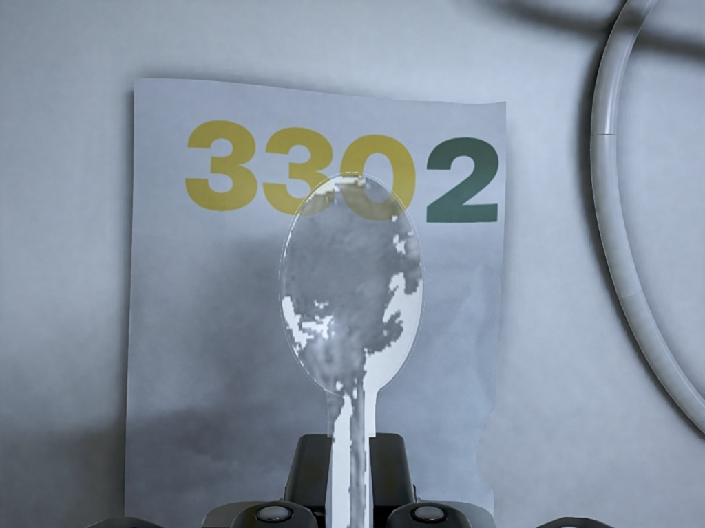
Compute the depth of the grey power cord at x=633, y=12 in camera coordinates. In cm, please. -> 22.1cm.
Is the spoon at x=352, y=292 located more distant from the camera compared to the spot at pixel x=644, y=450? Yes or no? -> No.
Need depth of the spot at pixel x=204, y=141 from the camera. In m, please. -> 0.215m.
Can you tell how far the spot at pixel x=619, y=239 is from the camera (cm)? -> 22.6cm.
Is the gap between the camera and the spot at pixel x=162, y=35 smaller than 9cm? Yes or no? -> No.
